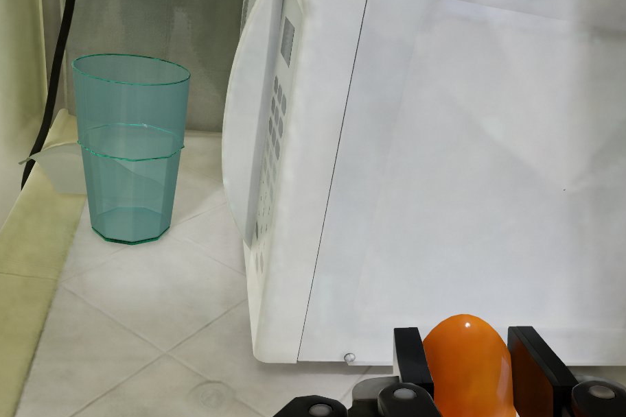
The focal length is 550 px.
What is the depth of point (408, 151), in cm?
28.2
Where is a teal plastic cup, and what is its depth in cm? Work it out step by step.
Position in the image: (125, 202)
Endpoints: (116, 242), (132, 54)
Apparent size = sqrt((132 - 116)**2 + (242 - 54)**2) = 189 px
Physical size ~ 15.8 cm
Distance = focal length * physical size / apparent size = 550 * 15.8 / 189 = 46.0 cm
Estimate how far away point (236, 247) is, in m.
0.487
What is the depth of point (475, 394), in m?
0.156
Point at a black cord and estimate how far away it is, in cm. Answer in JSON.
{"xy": [56, 66], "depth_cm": 54.7}
